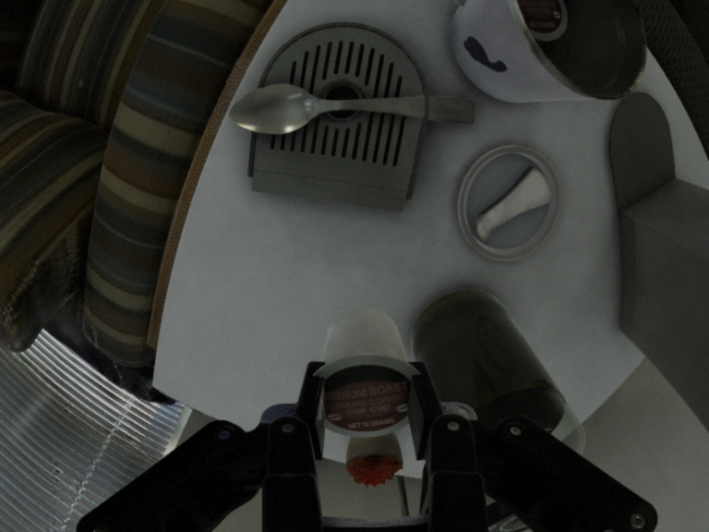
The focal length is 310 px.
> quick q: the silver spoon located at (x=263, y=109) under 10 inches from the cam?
Yes
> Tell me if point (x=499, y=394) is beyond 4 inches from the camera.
Yes
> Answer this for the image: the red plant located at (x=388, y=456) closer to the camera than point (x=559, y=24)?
No
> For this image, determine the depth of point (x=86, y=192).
11.7 inches
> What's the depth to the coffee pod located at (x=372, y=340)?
4.9 inches
